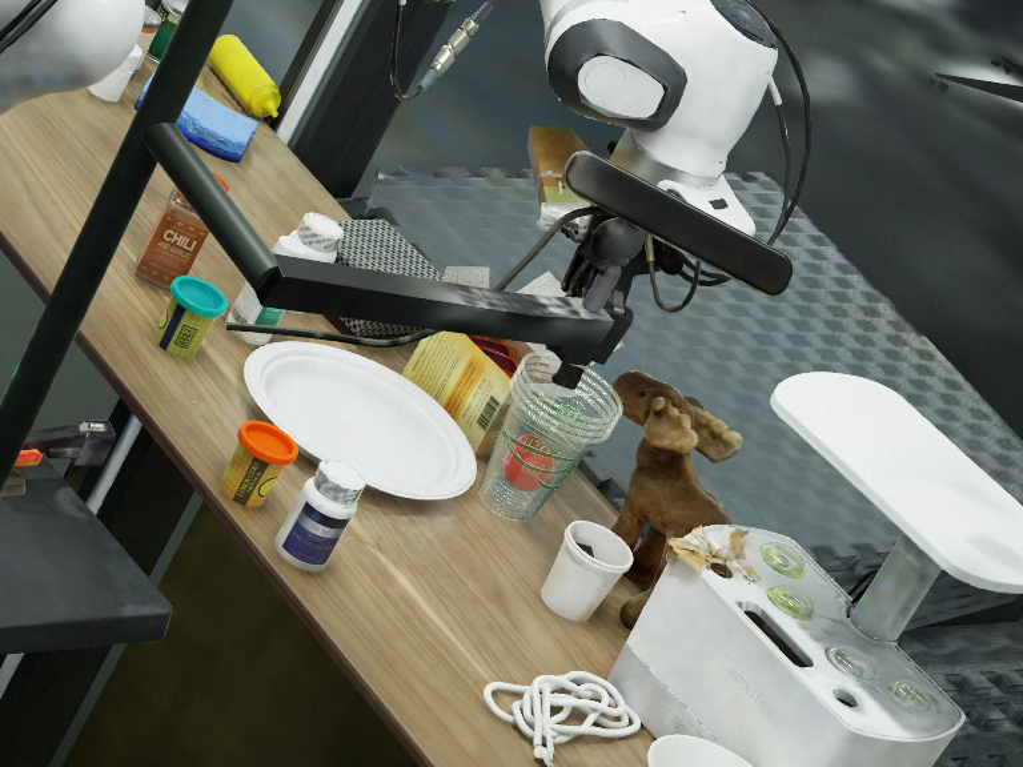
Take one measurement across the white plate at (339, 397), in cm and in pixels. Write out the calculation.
True size ≈ 21.9 cm
Opposite edges: (245, 365), (475, 474)
Size in pixels = sqrt((475 - 245)^2 + (474 - 365)^2) = 255 px
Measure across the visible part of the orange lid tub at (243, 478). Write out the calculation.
True size ≈ 3.9 cm
Opposite edges: (227, 466), (270, 489)
Size in pixels = sqrt((270 - 227)^2 + (489 - 466)^2) = 49 px
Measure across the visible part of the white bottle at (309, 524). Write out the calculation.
True size ≈ 4.6 cm
Opposite edges: (289, 513), (339, 541)
Size in pixels = sqrt((339 - 289)^2 + (541 - 513)^2) = 57 px
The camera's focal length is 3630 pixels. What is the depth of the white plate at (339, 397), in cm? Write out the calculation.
Depth = focal length * true size / size in pixels = 3630 * 21.9 / 255 = 311.8 cm
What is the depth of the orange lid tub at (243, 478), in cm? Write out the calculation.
Depth = focal length * true size / size in pixels = 3630 * 3.9 / 49 = 288.9 cm
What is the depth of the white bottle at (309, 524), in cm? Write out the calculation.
Depth = focal length * true size / size in pixels = 3630 * 4.6 / 57 = 292.9 cm
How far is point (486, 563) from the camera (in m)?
3.045
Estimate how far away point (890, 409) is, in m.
2.900
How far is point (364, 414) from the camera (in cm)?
315.7
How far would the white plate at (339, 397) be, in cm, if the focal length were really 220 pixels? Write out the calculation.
Depth = focal length * true size / size in pixels = 220 * 21.9 / 255 = 18.9 cm
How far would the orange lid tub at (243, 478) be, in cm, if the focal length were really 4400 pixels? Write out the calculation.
Depth = focal length * true size / size in pixels = 4400 * 3.9 / 49 = 350.2 cm
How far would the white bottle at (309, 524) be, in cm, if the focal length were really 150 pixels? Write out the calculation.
Depth = focal length * true size / size in pixels = 150 * 4.6 / 57 = 12.1 cm
